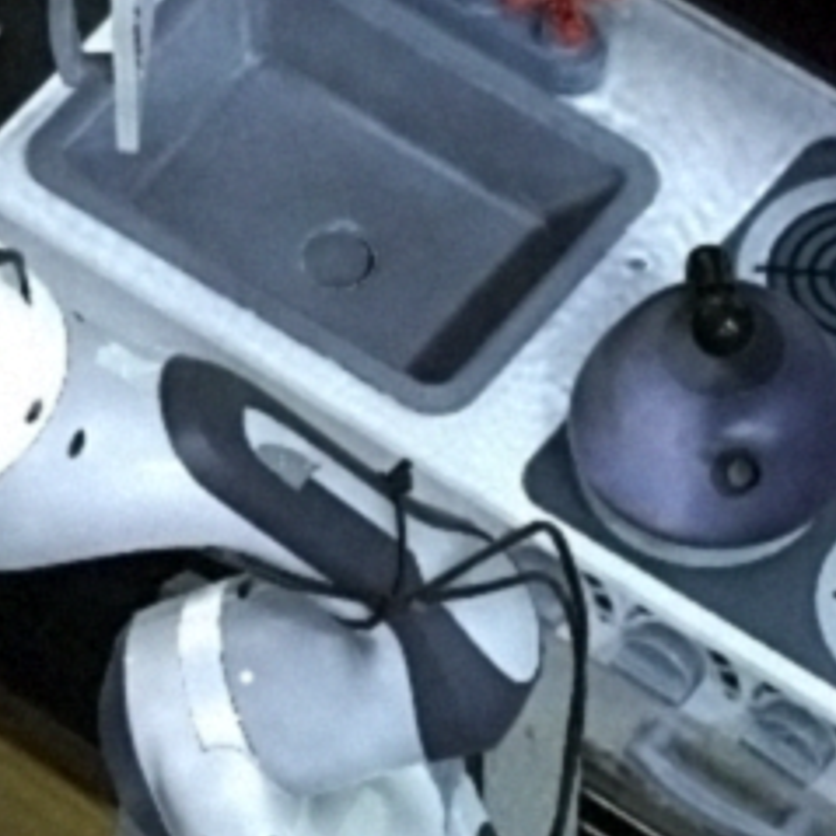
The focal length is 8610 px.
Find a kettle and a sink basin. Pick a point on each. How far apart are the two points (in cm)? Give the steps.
Kettle: at (669, 494), depth ≈ 385.0 cm
Sink basin: at (407, 194), depth ≈ 409.3 cm
Gap across the image ≈ 18.2 cm
Depth gap = 409.3 − 385.0 = 24.3 cm
Distance = √(gap across the image² + depth gap²) = √(18.2² + 24.3²) = 30.4 cm
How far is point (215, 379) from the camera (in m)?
3.39
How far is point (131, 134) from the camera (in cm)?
374.7
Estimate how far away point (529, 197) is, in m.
4.08
